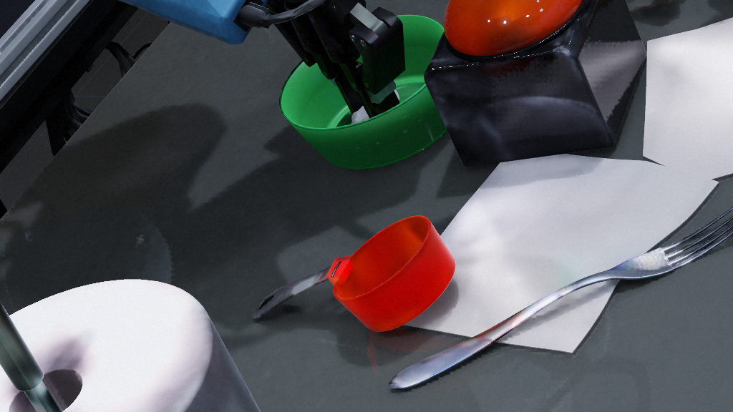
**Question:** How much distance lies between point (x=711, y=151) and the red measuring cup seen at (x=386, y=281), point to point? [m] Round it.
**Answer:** 0.2

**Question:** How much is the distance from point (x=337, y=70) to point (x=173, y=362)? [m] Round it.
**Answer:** 0.5

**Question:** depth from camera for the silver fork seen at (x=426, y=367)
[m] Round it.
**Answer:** 1.5

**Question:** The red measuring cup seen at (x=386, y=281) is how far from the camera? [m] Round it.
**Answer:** 1.5

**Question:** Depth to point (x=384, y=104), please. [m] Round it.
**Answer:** 1.7

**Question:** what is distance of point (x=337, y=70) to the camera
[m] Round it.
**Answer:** 1.7

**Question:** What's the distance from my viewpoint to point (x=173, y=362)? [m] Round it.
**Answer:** 1.2

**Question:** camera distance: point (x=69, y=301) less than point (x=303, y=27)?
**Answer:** yes

